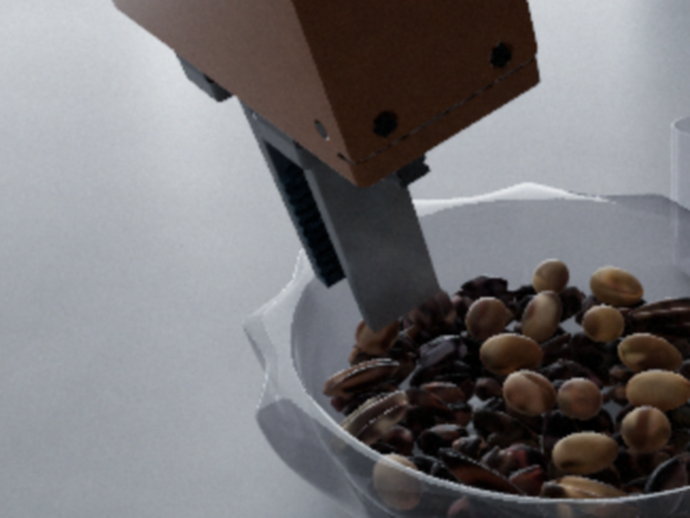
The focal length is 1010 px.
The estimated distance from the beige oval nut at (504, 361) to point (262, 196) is 22.4 cm.
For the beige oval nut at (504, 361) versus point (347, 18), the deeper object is the beige oval nut at (504, 361).
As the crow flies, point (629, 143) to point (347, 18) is 39.1 cm.
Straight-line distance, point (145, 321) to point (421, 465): 17.0 cm.
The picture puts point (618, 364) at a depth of 33.3 cm.
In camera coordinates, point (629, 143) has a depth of 53.2 cm.
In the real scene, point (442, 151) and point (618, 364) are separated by 23.0 cm, point to point.
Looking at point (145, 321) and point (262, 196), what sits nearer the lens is point (145, 321).
